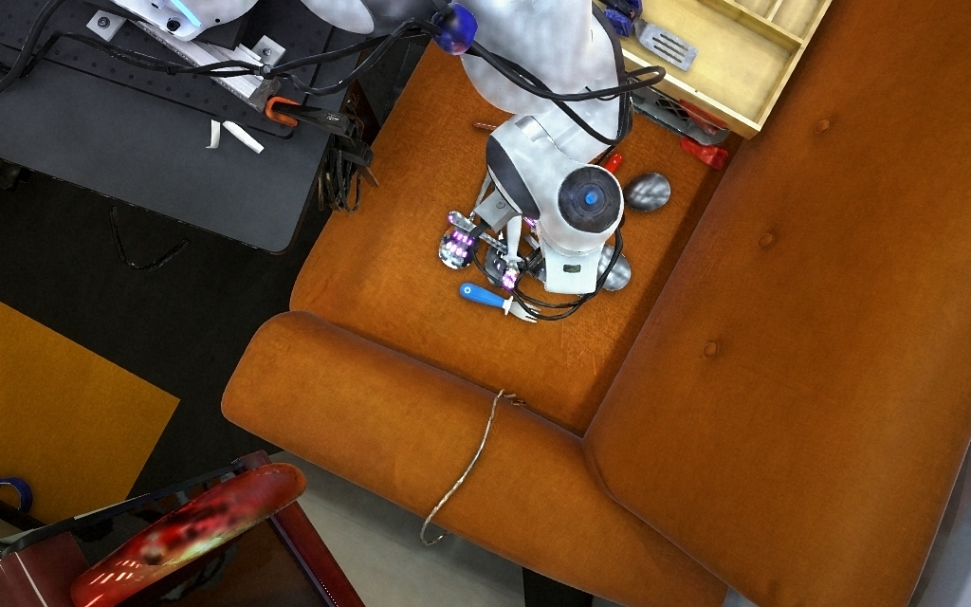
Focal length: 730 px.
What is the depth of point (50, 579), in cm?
26.5
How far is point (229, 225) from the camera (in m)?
0.90
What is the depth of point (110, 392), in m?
1.63
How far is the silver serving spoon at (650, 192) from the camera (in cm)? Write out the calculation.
Actual span: about 7.8 cm
Endpoints: (623, 192), (670, 192)
Span in pixels = 670 - 623 = 47 px
Distance = focal length * actual span / span in pixels = 730 * 7.8 / 47 = 121.1 cm
